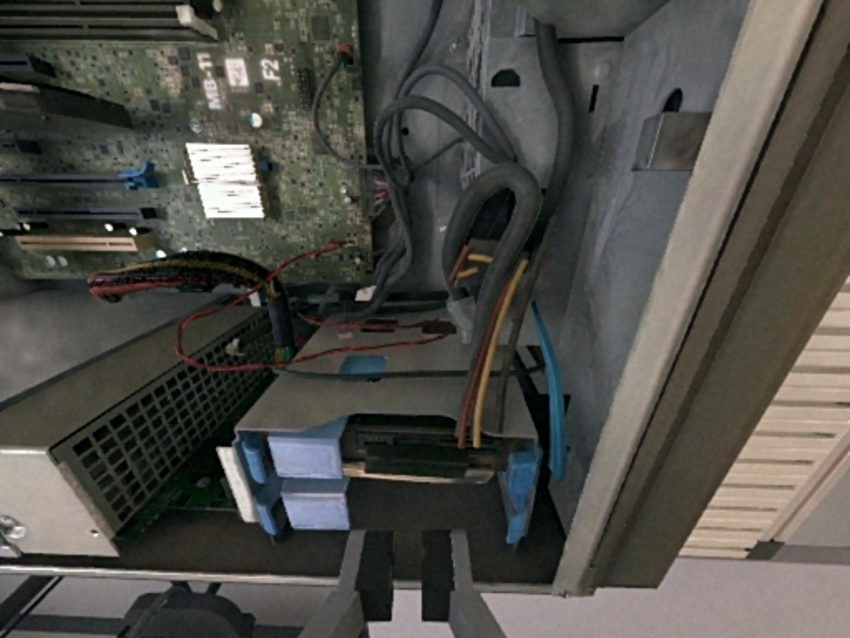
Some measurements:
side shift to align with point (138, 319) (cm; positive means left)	18.7
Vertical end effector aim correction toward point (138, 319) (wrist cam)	up
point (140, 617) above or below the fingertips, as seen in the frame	below
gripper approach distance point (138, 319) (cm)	11.4
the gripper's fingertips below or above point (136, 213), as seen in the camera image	below
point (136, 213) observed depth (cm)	20.3
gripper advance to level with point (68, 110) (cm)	10.0
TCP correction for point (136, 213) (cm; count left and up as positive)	[20.0, 9.9]
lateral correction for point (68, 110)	left
